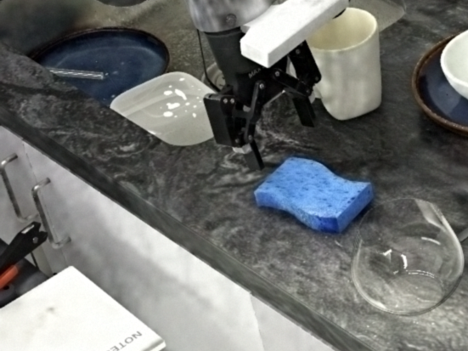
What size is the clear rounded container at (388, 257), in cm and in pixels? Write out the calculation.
True size ≈ 12.4 cm
Edge pixels: (394, 314), (422, 200)
Size in pixels = √((422 − 394)² + (314 − 200)²) = 117 px
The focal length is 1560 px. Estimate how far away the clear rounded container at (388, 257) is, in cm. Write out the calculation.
Distance = focal length × true size ÷ size in pixels = 1560 × 12.4 ÷ 117 = 165.3 cm
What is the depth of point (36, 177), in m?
2.078
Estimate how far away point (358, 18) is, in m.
1.886
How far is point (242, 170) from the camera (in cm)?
184.7
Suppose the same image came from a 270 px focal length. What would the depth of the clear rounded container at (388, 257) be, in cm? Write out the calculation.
Distance = focal length × true size ÷ size in pixels = 270 × 12.4 ÷ 117 = 28.6 cm
